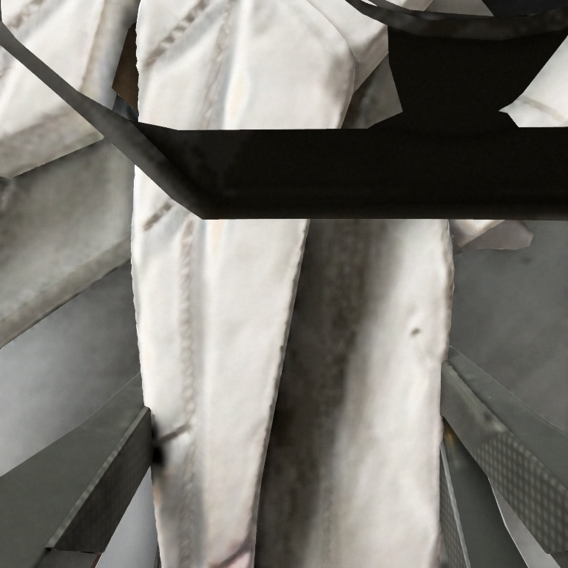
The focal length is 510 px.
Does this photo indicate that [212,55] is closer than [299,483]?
Yes

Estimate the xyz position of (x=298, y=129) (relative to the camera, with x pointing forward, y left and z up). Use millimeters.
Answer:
(21, -1, 6)

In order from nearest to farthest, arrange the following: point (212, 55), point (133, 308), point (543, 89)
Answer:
point (212, 55) → point (543, 89) → point (133, 308)

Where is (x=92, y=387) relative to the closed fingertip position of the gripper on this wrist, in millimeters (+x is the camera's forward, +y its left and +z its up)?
(40, 62, -13)

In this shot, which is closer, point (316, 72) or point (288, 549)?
point (316, 72)

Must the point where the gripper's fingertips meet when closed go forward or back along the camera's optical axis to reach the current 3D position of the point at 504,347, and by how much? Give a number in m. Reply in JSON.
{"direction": "forward", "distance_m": 0.042}

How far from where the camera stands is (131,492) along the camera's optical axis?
2.84 inches

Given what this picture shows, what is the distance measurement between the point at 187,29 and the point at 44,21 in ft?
0.075

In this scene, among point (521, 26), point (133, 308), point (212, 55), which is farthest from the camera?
point (133, 308)

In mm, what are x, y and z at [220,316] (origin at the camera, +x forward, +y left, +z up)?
(79, 10, -5)

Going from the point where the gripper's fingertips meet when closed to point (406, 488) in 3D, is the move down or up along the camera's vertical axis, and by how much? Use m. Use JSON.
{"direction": "down", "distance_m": 0.022}

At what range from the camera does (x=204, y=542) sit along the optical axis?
0.272 feet

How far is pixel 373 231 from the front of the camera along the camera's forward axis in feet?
0.317

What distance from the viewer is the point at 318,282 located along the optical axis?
0.097 metres

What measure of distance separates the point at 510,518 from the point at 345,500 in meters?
0.091

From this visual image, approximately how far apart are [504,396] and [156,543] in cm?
6.5

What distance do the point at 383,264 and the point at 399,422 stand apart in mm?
31

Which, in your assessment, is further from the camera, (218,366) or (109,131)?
(218,366)

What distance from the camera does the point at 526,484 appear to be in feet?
0.218

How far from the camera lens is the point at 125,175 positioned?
0.325ft

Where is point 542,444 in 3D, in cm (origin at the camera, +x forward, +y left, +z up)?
(6.9, -3.5, -2.2)

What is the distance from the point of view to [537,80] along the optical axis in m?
0.097

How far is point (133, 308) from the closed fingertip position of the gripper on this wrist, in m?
0.063

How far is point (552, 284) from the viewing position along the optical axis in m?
0.152

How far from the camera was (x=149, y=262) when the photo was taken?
0.255ft

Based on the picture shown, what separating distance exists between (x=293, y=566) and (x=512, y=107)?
9.9 cm
